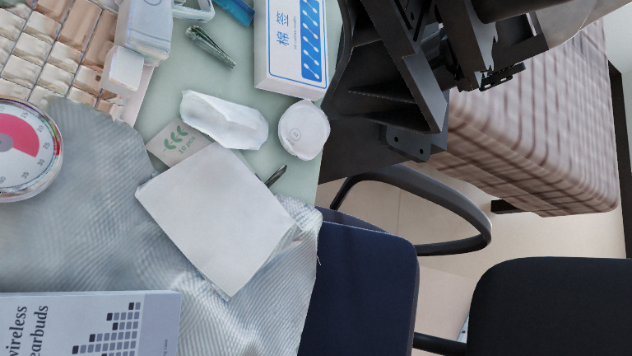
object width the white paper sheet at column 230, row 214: 119 mm
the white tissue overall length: 90 mm
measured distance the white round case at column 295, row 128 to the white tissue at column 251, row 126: 43 mm
